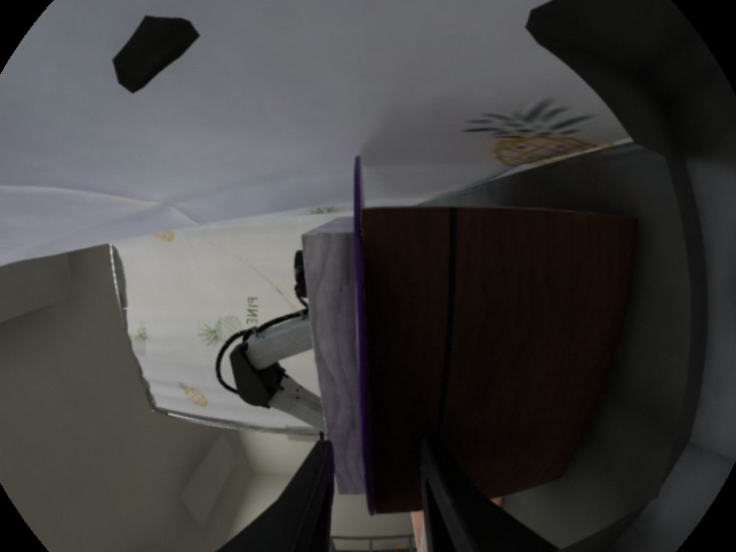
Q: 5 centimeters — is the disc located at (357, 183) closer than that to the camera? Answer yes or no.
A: No
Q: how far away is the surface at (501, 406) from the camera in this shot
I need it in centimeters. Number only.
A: 9.1
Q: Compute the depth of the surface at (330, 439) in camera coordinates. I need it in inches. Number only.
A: 4.3
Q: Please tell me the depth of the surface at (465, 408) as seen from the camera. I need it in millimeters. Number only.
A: 90
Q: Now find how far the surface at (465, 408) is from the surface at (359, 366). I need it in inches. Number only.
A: 2.0
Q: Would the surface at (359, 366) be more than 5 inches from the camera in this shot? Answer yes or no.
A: No
